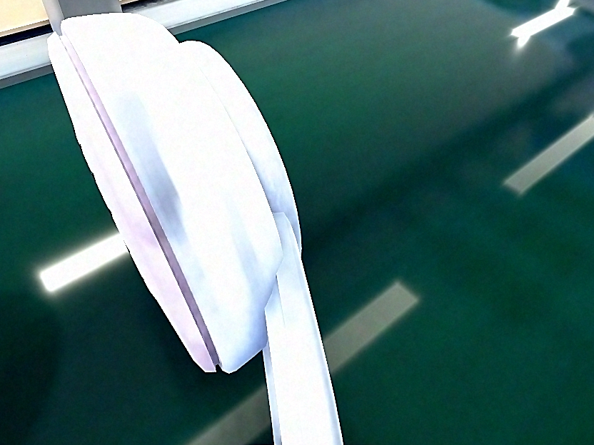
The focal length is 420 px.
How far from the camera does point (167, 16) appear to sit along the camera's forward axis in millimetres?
301

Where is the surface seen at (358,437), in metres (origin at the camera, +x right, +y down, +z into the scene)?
(0.017, 0.063, 0.127)

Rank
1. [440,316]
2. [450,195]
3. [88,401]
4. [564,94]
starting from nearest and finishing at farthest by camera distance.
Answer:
[88,401], [440,316], [450,195], [564,94]

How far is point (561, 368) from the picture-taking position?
0.482 ft

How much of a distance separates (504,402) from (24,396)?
148 mm

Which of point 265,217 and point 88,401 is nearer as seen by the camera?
point 265,217

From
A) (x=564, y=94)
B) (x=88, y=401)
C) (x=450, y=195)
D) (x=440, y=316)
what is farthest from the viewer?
(x=564, y=94)

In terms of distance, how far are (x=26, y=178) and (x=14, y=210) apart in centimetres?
2.1

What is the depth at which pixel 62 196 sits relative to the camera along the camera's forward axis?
183mm

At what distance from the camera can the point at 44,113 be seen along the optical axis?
225 mm

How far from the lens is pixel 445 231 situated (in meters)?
0.18

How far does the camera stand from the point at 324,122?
23.2cm

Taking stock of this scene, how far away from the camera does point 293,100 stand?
0.24 meters

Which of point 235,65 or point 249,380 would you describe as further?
point 235,65

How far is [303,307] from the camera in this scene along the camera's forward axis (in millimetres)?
81

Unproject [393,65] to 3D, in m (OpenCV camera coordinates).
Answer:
(0.061, -0.101, 0.277)

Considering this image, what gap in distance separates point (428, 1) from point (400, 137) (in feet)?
0.63

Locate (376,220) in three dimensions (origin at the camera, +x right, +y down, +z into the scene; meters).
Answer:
(0.033, -0.001, 0.186)

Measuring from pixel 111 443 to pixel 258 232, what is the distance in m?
0.09

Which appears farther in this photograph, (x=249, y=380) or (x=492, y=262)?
(x=492, y=262)

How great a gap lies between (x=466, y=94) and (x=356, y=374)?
189mm

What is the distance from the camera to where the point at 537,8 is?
0.35 m

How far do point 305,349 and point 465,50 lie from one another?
283 millimetres
